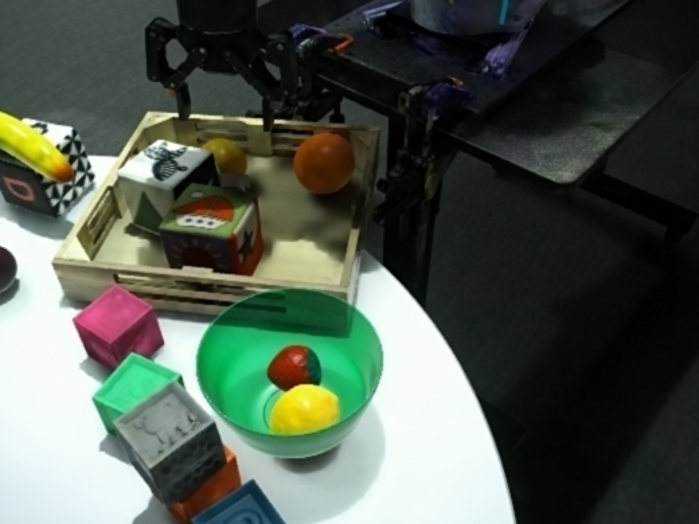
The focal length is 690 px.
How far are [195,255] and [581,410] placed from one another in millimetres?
1070

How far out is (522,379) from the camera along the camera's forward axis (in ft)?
5.042

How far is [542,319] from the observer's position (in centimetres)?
166.3

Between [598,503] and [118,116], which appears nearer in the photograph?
[598,503]

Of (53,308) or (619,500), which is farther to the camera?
(619,500)

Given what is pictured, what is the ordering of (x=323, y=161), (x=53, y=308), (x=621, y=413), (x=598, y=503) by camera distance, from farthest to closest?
(x=621, y=413) → (x=598, y=503) → (x=323, y=161) → (x=53, y=308)

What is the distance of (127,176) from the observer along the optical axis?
734mm

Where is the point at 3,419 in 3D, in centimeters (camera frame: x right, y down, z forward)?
(-31.2, 14.3, 61.0)

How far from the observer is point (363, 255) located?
2.502 feet

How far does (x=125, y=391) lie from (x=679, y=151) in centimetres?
202.8

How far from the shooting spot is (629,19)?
3.454 ft

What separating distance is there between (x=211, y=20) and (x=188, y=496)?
40.4 centimetres

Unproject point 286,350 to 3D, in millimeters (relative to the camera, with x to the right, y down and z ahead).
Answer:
(-56, 78, 609)

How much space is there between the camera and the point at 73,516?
54.5cm

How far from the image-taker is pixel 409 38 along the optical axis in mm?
992

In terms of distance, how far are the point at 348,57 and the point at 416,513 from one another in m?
0.634

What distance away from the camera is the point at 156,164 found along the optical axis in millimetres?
743
